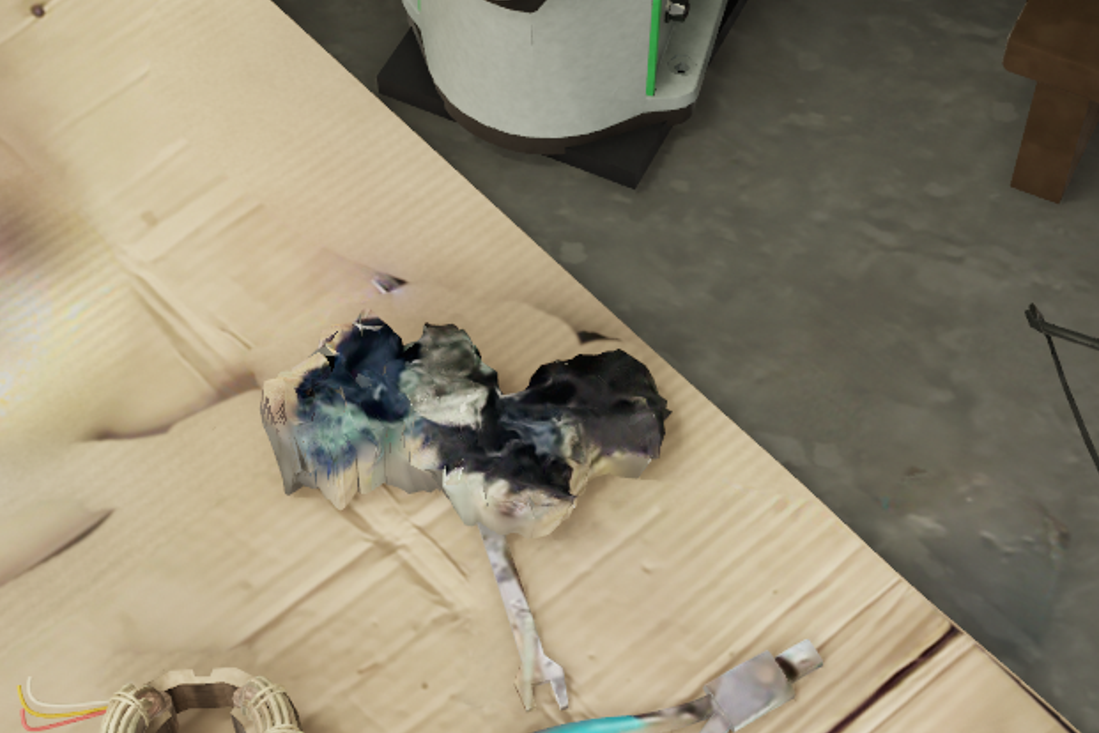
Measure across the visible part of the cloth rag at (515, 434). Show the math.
Real span ≈ 20.5 cm
Endpoints: (262, 394), (660, 458)
Apparent span = √((660 − 262)² + (458 − 394)²) = 403 px
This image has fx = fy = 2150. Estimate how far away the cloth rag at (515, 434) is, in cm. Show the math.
Distance from the camera = focal length × real span ÷ apparent span = 2150 × 20.5 ÷ 403 = 109.4 cm
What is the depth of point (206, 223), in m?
1.213
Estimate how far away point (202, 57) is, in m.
1.273
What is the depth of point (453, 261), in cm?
120.2
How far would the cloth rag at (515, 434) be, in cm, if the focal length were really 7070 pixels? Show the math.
Distance from the camera = focal length × real span ÷ apparent span = 7070 × 20.5 ÷ 403 = 359.6 cm
